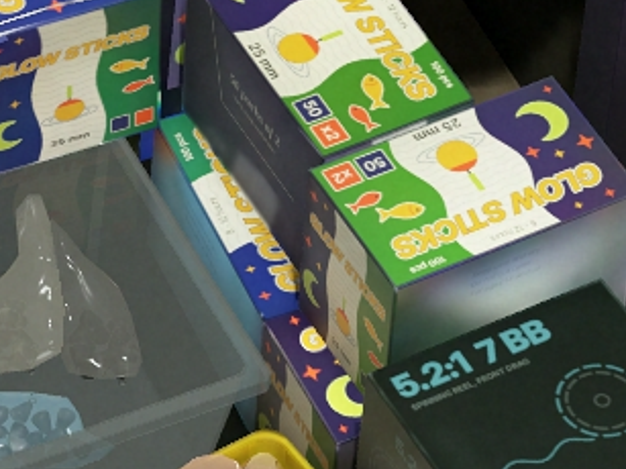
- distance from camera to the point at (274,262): 2.5 meters
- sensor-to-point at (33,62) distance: 2.4 meters
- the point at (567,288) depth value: 2.4 meters
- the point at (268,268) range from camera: 2.4 meters
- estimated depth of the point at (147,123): 2.5 meters
